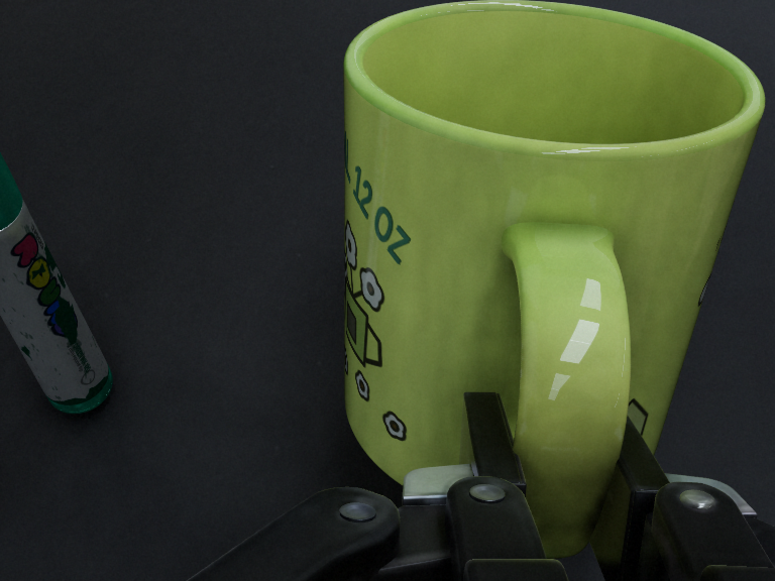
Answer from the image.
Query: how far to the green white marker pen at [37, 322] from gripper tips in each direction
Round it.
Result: Looks like 0.12 meters to the left, 0.01 meters up and 0.06 meters forward.
